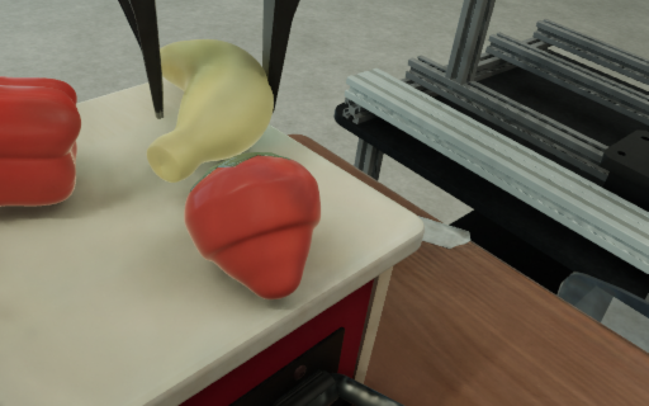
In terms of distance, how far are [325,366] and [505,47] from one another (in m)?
0.528

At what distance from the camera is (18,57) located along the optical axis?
1.988 meters

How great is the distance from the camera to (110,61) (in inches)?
80.45

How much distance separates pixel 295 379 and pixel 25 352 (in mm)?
96

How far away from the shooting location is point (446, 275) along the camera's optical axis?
1.240ft

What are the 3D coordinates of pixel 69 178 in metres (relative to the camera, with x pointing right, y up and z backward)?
(-0.082, 0.008, -0.213)

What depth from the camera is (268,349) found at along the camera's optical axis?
21.3 centimetres

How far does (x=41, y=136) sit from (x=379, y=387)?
18.6cm

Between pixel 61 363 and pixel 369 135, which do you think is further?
pixel 369 135

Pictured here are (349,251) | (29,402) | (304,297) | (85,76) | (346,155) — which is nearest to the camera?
(29,402)

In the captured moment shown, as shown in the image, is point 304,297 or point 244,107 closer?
point 304,297

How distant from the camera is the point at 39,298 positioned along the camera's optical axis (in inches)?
7.46

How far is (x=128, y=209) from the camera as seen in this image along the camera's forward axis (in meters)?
0.228

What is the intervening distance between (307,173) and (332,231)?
0.140ft

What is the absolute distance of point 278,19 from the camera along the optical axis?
236mm

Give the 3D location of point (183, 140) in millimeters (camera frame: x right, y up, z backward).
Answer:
(-46, 21, -217)

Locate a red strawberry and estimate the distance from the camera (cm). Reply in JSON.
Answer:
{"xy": [250, 216], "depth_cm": 18.2}

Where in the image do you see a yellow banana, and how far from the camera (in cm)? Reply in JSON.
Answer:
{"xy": [217, 127], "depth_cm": 22.4}

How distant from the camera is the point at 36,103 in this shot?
0.203 metres
